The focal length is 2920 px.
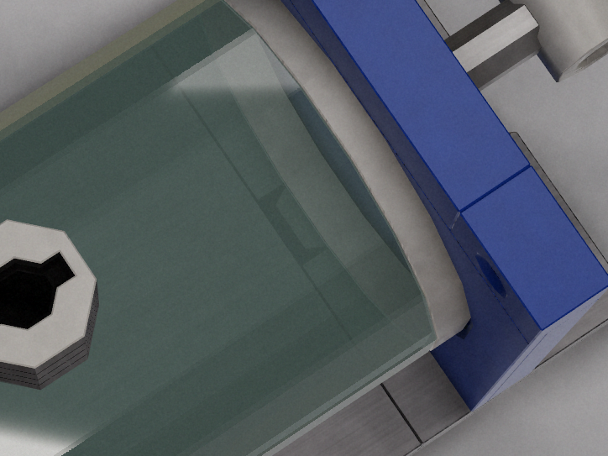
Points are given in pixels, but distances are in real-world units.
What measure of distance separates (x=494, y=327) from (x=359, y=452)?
84 mm

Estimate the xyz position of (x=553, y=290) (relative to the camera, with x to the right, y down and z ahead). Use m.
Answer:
(0.045, 0.011, 0.525)

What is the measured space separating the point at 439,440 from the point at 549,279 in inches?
5.35

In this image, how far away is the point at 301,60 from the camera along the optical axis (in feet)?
1.815

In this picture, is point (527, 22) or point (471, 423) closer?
point (527, 22)

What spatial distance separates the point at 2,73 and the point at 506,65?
13.5 cm

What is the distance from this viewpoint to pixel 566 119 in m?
0.670

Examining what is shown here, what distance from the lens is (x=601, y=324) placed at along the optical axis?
0.645 metres

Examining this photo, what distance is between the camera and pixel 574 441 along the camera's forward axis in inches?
25.84

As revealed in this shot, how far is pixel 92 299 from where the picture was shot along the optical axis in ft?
1.689

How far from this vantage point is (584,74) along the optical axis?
672mm

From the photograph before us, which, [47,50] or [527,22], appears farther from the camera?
[47,50]

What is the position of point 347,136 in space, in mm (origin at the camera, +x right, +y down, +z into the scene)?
(8, -17, 549)

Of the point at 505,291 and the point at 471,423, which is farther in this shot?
the point at 471,423

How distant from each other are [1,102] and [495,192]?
6.78 inches

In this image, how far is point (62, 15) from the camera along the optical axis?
66.8cm

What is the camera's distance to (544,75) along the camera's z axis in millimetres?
671
